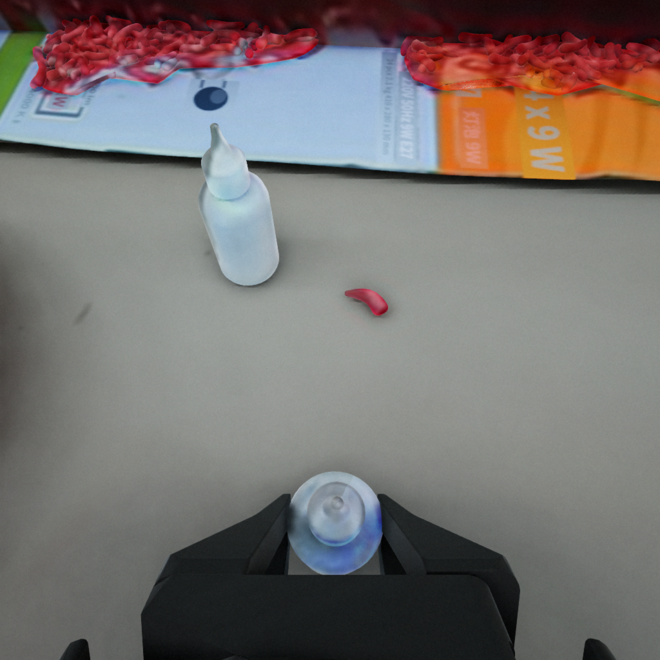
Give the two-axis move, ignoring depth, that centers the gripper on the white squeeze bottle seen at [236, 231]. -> Shift it 4.4 centimeters to the left and 9.7 centimeters up.
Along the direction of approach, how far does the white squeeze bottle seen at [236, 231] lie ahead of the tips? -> About 6.8 centimeters.
